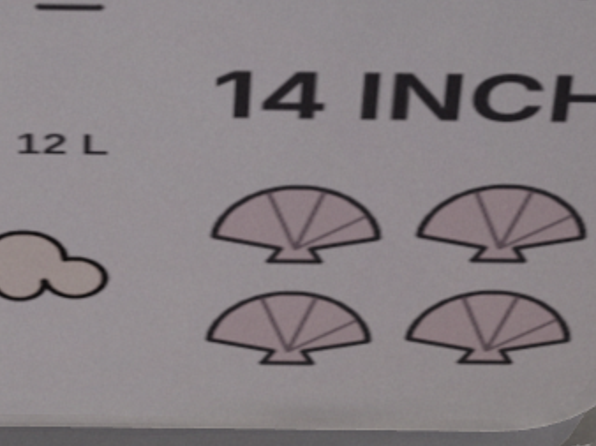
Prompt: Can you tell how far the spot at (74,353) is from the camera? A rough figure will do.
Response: ~89 cm

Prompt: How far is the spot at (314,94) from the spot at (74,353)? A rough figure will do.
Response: ~9 cm

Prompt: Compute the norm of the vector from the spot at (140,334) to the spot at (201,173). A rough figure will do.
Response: ~5 cm

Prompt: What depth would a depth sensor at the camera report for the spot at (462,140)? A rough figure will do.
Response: ~84 cm

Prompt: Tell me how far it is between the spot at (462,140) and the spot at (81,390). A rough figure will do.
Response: ~11 cm

